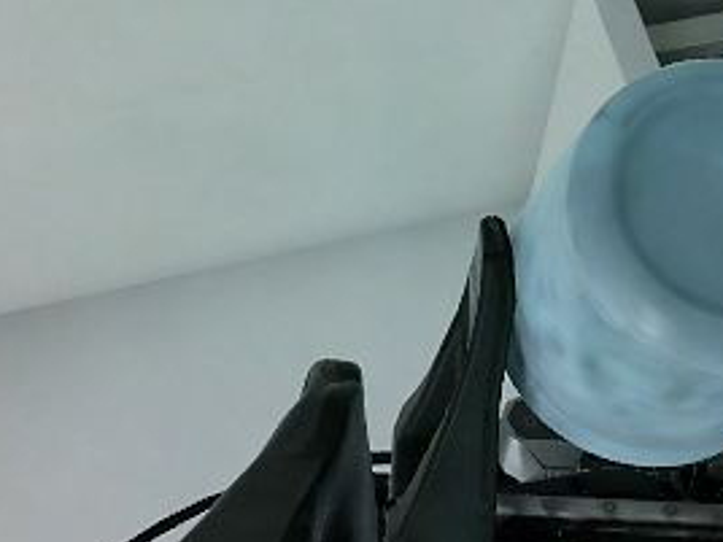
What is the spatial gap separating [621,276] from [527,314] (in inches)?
1.80

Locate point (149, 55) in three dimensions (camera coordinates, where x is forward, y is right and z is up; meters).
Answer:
(0.826, -0.179, 0.185)

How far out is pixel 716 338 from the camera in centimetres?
15.8

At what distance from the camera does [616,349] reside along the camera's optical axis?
0.17 m

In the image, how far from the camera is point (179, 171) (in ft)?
3.46

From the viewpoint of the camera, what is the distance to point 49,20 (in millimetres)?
751

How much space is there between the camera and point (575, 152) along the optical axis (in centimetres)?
17.2

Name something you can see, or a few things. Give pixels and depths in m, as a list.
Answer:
- blue cup (675, 257): 0.162 m

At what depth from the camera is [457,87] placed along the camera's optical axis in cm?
99.6

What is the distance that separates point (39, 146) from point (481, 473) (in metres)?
0.81

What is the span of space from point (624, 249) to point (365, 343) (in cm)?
116.4

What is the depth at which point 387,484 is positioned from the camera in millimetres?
258

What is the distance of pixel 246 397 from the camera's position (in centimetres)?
131.1

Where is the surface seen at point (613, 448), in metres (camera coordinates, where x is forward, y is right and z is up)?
(0.223, 0.057, -0.039)
